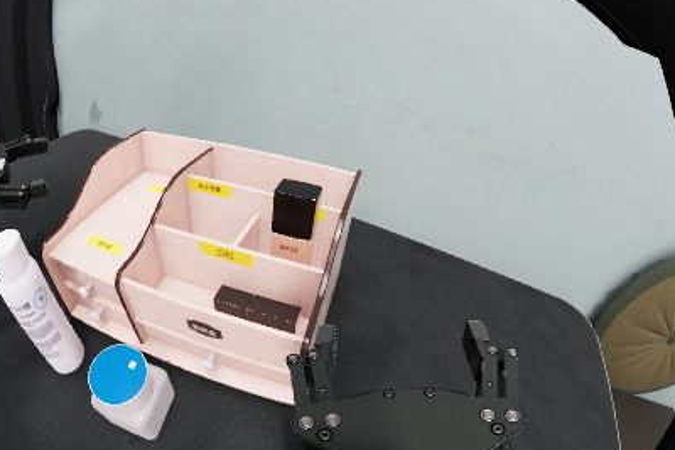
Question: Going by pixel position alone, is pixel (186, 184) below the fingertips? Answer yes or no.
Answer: No.

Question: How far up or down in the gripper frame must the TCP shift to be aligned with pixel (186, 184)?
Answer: Move the gripper 5.9 cm up.

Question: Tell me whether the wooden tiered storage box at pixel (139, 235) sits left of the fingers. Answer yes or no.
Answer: yes

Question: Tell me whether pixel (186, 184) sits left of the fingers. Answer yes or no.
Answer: yes

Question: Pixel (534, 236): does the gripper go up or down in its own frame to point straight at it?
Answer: Shift down.

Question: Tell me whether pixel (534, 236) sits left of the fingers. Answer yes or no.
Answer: no

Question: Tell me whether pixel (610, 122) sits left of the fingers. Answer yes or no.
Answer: no

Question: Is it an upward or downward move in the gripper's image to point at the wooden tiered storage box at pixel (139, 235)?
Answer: Looks like up.

